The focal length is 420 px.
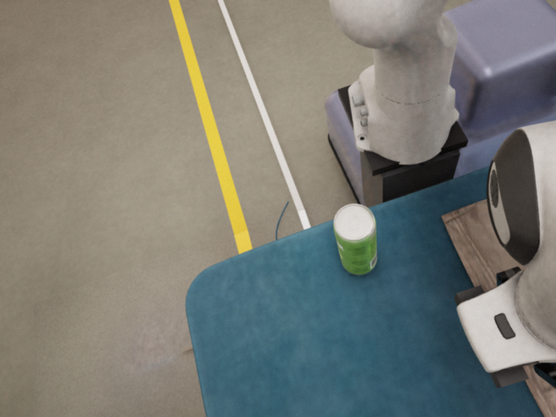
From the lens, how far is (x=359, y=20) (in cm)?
43.8

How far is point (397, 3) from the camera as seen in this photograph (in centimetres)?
41.6

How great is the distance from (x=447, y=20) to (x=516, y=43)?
0.32 m

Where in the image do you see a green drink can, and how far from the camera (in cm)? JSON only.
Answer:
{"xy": [362, 235], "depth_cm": 55.0}

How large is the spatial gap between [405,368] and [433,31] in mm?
447

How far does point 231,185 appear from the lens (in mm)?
1696

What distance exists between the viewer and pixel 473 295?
41.6 cm

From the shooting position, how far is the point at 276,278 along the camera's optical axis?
703 millimetres

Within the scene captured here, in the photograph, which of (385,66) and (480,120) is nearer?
(385,66)

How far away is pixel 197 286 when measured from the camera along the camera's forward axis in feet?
2.39

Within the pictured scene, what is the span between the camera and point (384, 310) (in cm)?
64.3

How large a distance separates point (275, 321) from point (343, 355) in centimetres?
11.7

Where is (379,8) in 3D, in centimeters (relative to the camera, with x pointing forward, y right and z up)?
(42.0, 10.1, 19.9)

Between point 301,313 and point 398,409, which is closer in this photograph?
point 398,409

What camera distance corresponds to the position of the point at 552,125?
32.3 cm

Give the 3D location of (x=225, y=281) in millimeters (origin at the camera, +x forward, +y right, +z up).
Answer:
(721, -90, -125)

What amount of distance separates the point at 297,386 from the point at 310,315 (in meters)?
0.11

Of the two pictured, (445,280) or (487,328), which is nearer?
(487,328)
